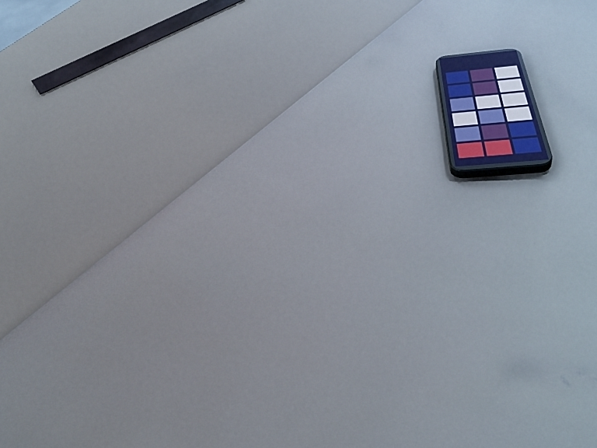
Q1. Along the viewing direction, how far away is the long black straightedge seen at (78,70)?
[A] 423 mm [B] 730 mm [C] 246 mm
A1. B

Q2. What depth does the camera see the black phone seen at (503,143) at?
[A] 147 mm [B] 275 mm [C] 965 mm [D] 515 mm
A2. D

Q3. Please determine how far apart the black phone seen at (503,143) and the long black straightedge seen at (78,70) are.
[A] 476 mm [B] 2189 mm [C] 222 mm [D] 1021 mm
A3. A

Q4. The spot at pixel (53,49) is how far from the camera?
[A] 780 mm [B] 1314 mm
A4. A

